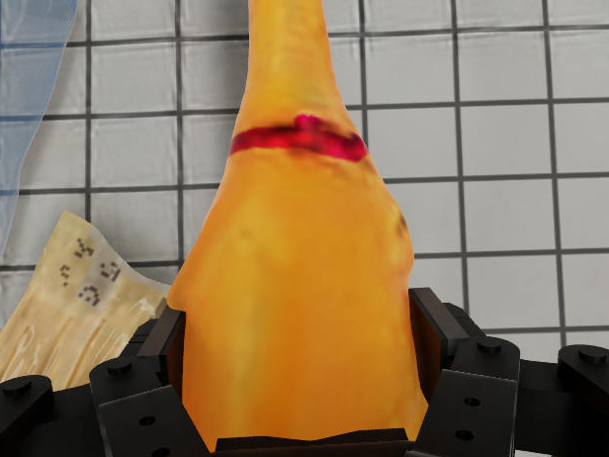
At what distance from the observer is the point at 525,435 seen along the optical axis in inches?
4.15

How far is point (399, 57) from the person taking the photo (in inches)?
10.70

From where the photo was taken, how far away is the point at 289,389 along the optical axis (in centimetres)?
11.6

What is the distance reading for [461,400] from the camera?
3.23 inches

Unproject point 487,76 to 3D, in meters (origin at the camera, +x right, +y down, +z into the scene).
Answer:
(0.094, -0.078, 0.271)

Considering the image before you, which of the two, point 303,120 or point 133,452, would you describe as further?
point 303,120

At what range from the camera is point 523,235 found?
266mm

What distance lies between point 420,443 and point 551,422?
4.6 cm

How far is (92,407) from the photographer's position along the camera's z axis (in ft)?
0.338

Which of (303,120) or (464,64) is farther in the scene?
(464,64)

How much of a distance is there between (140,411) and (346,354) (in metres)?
0.050

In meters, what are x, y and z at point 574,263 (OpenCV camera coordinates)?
(0.136, 0.018, 0.265)

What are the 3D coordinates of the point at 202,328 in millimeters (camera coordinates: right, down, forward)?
(-25, 25, 129)

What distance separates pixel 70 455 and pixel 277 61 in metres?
0.111

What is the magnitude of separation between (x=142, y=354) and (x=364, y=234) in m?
0.060

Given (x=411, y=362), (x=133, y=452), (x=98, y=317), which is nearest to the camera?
(x=133, y=452)

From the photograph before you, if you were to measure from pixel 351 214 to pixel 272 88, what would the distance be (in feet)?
0.143

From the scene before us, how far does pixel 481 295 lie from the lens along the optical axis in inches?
10.39

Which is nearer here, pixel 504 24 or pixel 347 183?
pixel 347 183

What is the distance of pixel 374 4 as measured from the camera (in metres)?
0.273

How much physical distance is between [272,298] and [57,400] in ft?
0.162

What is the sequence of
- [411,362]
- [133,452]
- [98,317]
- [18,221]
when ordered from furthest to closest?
[18,221], [98,317], [411,362], [133,452]

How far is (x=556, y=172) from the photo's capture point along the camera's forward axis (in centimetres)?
26.8
